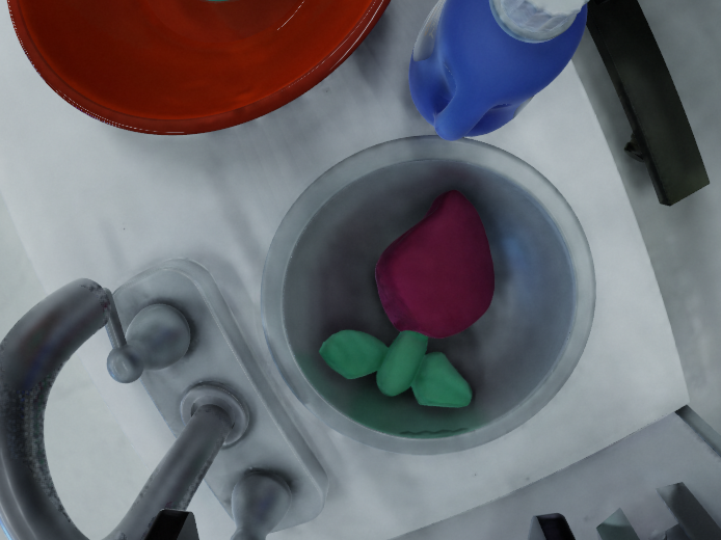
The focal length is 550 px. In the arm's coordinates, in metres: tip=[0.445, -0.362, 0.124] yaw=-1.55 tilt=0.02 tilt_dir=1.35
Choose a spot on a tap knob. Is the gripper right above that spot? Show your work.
Tap knob: pixel (149, 334)
Where the gripper would land: (375, 286)
Offset right in the image ≈ -0.094 m
Offset up in the image ≈ 0.006 m (measured parallel to the ground, though from here the point appears below the landing spot)
Image right, in the arm's axes = (cos(yaw), sin(yaw)) = (cos(-1.55), sin(-1.55)) = (0.021, -1.000)
Image up, in the arm's axes = (-sin(yaw), cos(yaw)) = (1.000, 0.021)
Move = offset right · image right + offset up · image up = -0.094 · (0.021, -1.000) + 0.006 · (1.000, 0.021) = (0.004, 0.094) m
Target = tip + move = (0.445, -0.362) + (0.004, 0.094) = (0.449, -0.268) m
Length of the move = √(0.004² + 0.094²) = 0.094 m
Lined up (within 0.02 m)? 0.094 ≥ 0.02, so no
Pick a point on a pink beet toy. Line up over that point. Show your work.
Pink beet toy: pixel (442, 303)
Where the gripper would land: (375, 286)
Offset right in the image ≈ 0.035 m
Offset up in the image ≈ 0.003 m
Image right, in the arm's axes = (cos(yaw), sin(yaw)) = (cos(-1.55), sin(-1.55)) = (0.021, -1.000)
Image up, in the arm's axes = (-sin(yaw), cos(yaw)) = (1.000, 0.021)
Move = offset right · image right + offset up · image up = 0.035 · (0.021, -1.000) + 0.003 · (1.000, 0.021) = (0.004, -0.035) m
Target = tip + move = (0.445, -0.362) + (0.004, -0.035) = (0.449, -0.397) m
Length of the move = √(0.004² + (-0.035)²) = 0.035 m
Lined up to begin with (within 0.02 m)? 0.035 ≥ 0.02, so no
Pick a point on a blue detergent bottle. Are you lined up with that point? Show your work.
Blue detergent bottle: pixel (454, 56)
Where the gripper would land: (375, 286)
Offset right in the image ≈ 0.025 m
Offset up in the image ≈ 0.110 m
Image right, in the arm's axes = (cos(yaw), sin(yaw)) = (cos(-1.55), sin(-1.55)) = (0.021, -1.000)
Image up, in the arm's axes = (-sin(yaw), cos(yaw)) = (1.000, 0.021)
Move = offset right · image right + offset up · image up = 0.025 · (0.021, -1.000) + 0.110 · (1.000, 0.021) = (0.111, -0.023) m
Target = tip + move = (0.445, -0.362) + (0.111, -0.023) = (0.556, -0.385) m
Length of the move = √(0.111² + (-0.023)²) = 0.113 m
Lined up (within 0.02 m)? 0.113 ≥ 0.02, so no
